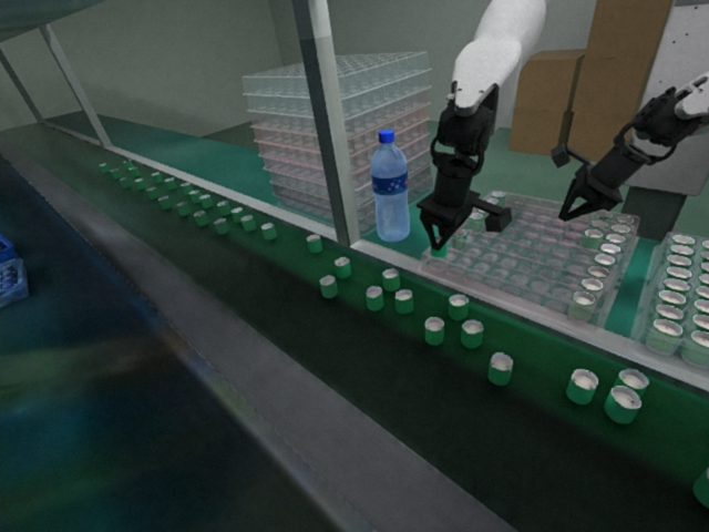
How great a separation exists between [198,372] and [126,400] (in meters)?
0.107

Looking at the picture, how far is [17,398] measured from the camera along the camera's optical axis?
586 millimetres

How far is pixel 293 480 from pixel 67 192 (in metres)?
1.495

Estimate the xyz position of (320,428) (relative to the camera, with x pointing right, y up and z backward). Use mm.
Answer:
(-43, -209, -457)

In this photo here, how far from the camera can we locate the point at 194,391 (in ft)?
1.797

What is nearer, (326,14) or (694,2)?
(326,14)

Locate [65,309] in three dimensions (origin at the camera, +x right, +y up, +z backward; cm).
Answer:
(-61.2, -9.3, -76.9)

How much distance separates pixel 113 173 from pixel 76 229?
1.582 feet

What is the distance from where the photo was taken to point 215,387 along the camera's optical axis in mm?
549

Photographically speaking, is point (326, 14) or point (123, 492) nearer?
point (123, 492)

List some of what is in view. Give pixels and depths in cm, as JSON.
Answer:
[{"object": "blue water bottle", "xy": [392, 166], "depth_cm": 68.3}, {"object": "green cylinder", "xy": [627, 400], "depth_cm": 41.7}]

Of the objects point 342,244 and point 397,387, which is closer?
point 397,387

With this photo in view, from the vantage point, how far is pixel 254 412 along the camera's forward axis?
1.652ft

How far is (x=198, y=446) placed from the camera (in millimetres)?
475

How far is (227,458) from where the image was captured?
0.456 meters

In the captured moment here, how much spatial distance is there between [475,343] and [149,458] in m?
0.476

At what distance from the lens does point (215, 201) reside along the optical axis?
1.154 m

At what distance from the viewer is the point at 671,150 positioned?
559 mm
